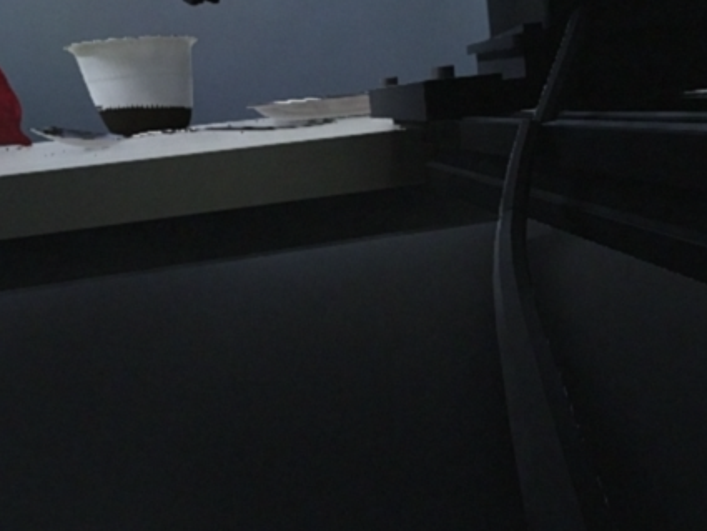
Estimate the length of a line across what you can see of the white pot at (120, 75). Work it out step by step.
True span ≈ 6.0 cm
Opposite edges: (130, 36), (131, 104)
Apparent span = √((131 − 130)² + (104 − 36)²) = 68 px
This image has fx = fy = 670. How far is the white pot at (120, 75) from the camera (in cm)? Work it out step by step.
Distance from the camera = focal length × true span / apparent span = 670 × 6.0 / 68 = 59.1 cm
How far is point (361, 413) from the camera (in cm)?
7.9
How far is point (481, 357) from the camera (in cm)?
9.2
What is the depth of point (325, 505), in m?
0.062
